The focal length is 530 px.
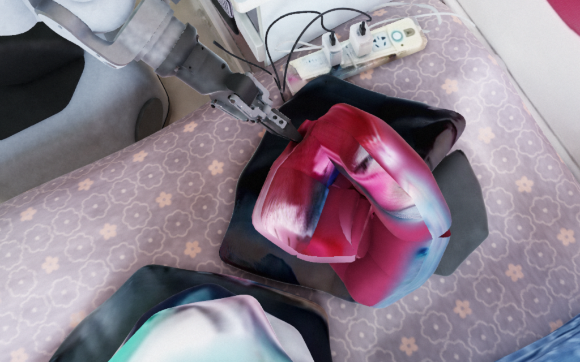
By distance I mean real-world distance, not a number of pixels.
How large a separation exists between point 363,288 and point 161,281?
0.286 m

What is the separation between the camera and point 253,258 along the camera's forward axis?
2.563ft

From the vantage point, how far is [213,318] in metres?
0.599

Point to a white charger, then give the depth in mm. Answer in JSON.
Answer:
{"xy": [330, 46], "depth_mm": 829}

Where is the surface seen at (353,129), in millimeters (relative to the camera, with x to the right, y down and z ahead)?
(73, -58, 599)

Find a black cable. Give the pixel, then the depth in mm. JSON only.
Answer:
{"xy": [340, 8], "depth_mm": 764}

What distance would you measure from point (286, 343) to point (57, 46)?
776 millimetres

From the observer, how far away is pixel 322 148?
0.640m

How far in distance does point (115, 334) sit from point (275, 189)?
32.9cm

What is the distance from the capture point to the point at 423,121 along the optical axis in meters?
0.774

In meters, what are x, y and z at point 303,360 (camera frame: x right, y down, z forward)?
(0.016, 0.221, 0.645)

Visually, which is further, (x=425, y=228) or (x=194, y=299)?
(x=194, y=299)

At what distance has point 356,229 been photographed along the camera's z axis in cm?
61.9

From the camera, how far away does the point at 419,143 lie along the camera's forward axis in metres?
0.762

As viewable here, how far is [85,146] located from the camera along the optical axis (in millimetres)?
1111

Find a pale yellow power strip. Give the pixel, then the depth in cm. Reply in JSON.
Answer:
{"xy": [307, 68], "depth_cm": 86.5}

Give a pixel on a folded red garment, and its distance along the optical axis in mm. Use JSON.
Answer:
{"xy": [366, 220], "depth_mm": 632}

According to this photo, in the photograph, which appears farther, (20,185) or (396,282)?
(20,185)

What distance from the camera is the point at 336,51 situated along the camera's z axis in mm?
826

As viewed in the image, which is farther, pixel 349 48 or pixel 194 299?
pixel 349 48

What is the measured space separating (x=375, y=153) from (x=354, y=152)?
0.025 meters

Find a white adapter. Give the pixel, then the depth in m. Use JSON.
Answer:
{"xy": [365, 39], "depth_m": 0.828}

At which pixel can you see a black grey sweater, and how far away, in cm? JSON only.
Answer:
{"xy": [227, 16], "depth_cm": 80.7}
